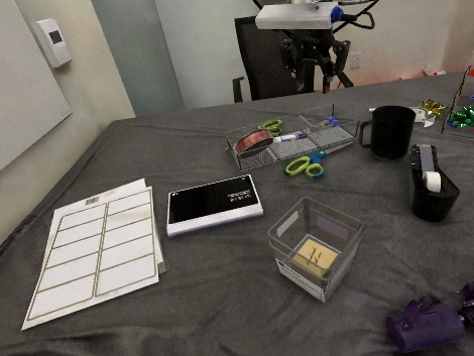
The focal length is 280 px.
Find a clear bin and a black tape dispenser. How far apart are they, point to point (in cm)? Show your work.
Clear bin: pixel (318, 219), depth ≈ 45.1 cm
Black tape dispenser: pixel (437, 203), depth ≈ 45.8 cm
Offset across the image ≈ 19.6 cm
Depth offset = 45.8 − 45.1 = 0.7 cm
Distance = √(offset across the image² + depth offset²) = √(19.6² + 0.7²) = 19.6 cm
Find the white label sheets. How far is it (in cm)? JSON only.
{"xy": [84, 260], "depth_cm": 53.7}
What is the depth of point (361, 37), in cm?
204.5
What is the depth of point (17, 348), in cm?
41.7
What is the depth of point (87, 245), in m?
0.569
